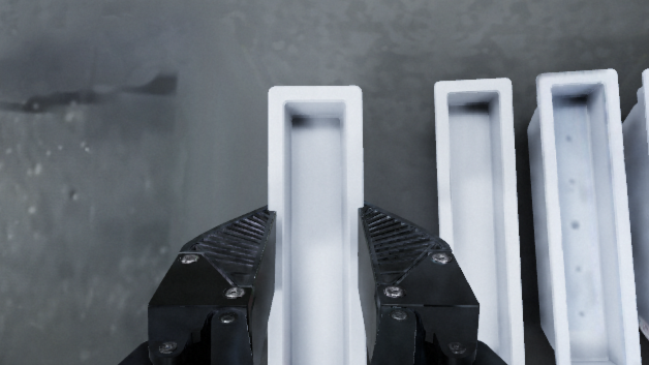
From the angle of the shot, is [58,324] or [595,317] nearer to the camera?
[595,317]

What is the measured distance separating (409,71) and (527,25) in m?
0.065

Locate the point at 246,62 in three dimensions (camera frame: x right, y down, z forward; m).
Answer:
(-0.044, -0.067, 0.287)

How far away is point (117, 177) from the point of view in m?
0.292

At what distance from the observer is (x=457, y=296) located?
0.412ft

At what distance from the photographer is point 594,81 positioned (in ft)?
0.748

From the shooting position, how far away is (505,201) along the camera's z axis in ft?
0.750

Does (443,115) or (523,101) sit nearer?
(443,115)

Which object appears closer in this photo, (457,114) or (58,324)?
(457,114)

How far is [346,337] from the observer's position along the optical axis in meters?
0.188

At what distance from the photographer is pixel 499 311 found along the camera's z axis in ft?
0.787

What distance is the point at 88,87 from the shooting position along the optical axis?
0.976 ft

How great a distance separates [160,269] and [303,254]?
12.2cm

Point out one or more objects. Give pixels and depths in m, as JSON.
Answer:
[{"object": "housing", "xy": [579, 336], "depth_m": 0.236}]

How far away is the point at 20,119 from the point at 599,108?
31.0 centimetres

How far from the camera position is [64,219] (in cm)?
29.4

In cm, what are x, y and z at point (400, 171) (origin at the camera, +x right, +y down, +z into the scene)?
(4.0, -0.6, 27.4)

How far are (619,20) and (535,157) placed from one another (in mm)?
86
